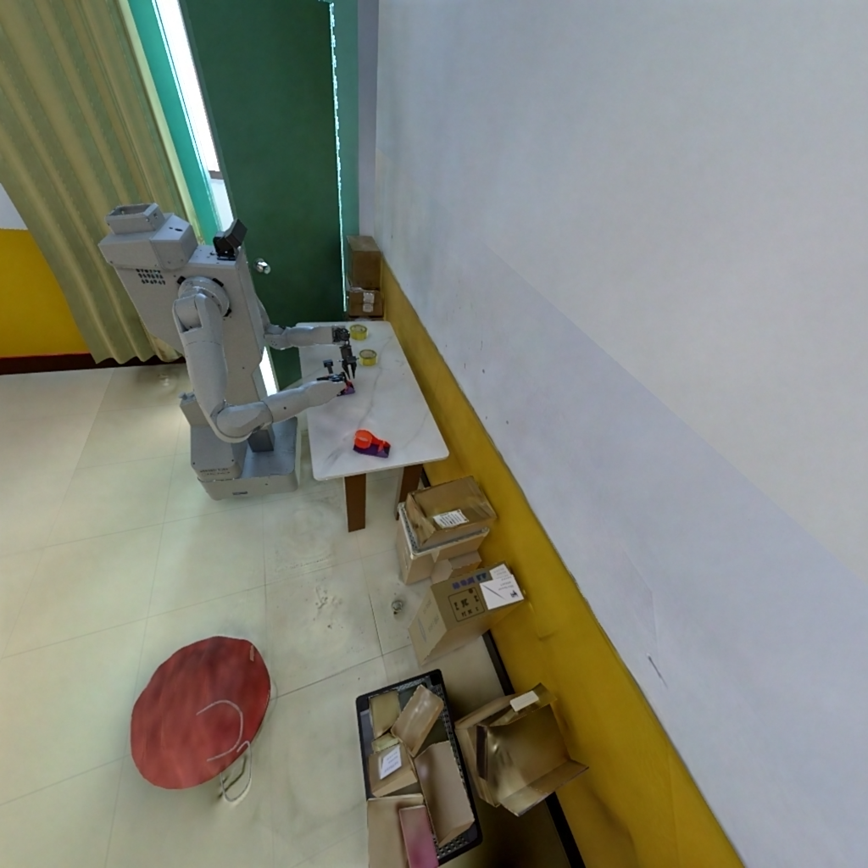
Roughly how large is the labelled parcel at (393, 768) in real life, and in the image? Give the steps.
Real size ≈ 14.6 cm
Edge pixels: (369, 778), (411, 761)
Size in pixels = √((411 - 369)² + (778 - 761)²) = 45 px
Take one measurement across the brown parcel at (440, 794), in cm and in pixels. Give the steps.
Real size ≈ 13.5 cm
Edge pixels: (424, 799), (464, 788)
Size in pixels = √((464 - 424)² + (799 - 788)²) = 41 px
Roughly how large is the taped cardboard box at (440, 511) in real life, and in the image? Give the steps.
Real size ≈ 34.6 cm
Edge pixels: (408, 522), (483, 498)
Size in pixels = √((483 - 408)² + (522 - 498)²) = 79 px
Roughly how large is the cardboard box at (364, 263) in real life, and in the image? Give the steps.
Real size ≈ 37.5 cm
Edge pixels: (364, 235), (364, 287)
Size in pixels = 287 - 235 = 52 px
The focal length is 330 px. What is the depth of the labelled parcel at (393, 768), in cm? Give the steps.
Distance from the camera = focal length · real size / size in pixels = 330 · 14.6 / 45 = 107.1 cm
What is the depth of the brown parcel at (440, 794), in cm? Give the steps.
Distance from the camera = focal length · real size / size in pixels = 330 · 13.5 / 41 = 108.7 cm
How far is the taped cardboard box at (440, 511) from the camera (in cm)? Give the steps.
Distance from the camera = focal length · real size / size in pixels = 330 · 34.6 / 79 = 144.5 cm
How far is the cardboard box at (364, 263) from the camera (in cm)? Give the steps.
Distance from the camera = focal length · real size / size in pixels = 330 · 37.5 / 52 = 238.0 cm
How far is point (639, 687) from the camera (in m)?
0.845
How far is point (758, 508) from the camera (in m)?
0.555
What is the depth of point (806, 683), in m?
0.532
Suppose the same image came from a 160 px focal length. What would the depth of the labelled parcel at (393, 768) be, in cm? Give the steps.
Distance from the camera = focal length · real size / size in pixels = 160 · 14.6 / 45 = 51.9 cm
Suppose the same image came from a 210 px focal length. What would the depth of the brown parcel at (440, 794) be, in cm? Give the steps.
Distance from the camera = focal length · real size / size in pixels = 210 · 13.5 / 41 = 69.1 cm
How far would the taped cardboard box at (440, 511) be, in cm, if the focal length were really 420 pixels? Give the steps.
Distance from the camera = focal length · real size / size in pixels = 420 · 34.6 / 79 = 183.9 cm
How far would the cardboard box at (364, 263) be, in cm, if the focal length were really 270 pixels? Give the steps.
Distance from the camera = focal length · real size / size in pixels = 270 · 37.5 / 52 = 194.7 cm
